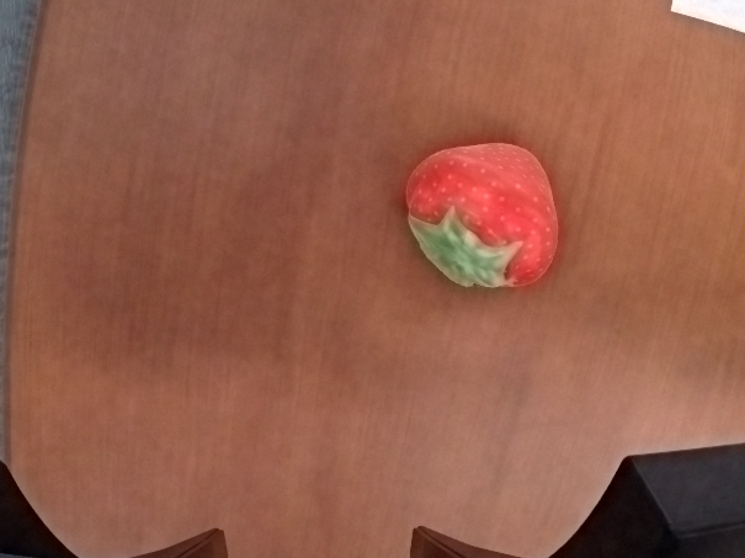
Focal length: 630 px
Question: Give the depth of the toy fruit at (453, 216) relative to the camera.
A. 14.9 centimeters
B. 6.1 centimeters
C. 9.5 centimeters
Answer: A. 14.9 centimeters

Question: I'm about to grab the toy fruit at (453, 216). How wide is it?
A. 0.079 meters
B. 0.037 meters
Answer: B. 0.037 meters

